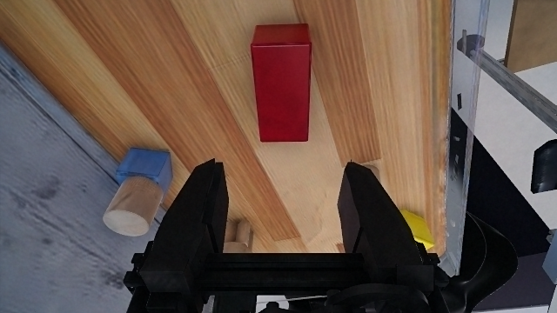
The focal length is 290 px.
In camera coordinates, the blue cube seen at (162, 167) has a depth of 209 mm.
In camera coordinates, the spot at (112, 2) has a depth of 153 mm.
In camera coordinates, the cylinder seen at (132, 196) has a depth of 186 mm.
